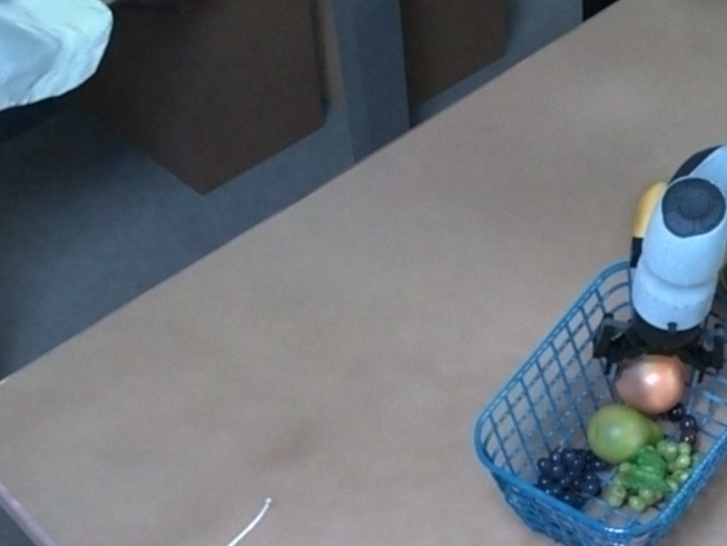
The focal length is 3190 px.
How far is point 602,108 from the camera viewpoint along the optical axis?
3999 millimetres

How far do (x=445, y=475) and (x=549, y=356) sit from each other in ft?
0.684

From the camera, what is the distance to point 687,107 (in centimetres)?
399.0

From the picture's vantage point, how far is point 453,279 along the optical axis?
3.839m

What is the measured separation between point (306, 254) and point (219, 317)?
138 mm

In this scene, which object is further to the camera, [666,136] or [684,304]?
[666,136]

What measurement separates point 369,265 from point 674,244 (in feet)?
1.994

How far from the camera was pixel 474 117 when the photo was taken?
4.004m

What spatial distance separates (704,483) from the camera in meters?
3.572

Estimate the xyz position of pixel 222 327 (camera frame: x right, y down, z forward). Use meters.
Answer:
(-0.169, 0.064, 3.816)

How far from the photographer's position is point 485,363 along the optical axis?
375.3 centimetres

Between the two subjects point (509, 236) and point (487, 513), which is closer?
point (487, 513)

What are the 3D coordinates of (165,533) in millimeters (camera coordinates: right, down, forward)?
(-225, 295, 3630)

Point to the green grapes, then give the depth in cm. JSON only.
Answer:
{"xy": [642, 478], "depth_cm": 356.1}

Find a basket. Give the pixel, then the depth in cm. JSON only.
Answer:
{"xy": [697, 479], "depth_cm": 347.7}

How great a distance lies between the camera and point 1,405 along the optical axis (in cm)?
376.4

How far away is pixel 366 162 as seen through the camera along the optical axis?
13.020ft

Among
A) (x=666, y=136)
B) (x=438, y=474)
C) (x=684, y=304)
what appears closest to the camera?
(x=684, y=304)

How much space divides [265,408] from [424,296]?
0.805ft
